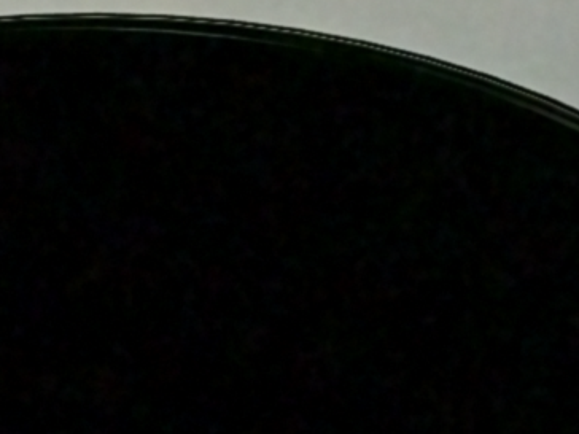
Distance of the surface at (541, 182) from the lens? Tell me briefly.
About 22.1cm from the camera.

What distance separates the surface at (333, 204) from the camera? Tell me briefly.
The camera is 23.4cm from the surface at (333, 204).

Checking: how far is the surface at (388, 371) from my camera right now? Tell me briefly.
I'd estimate 24.2cm.

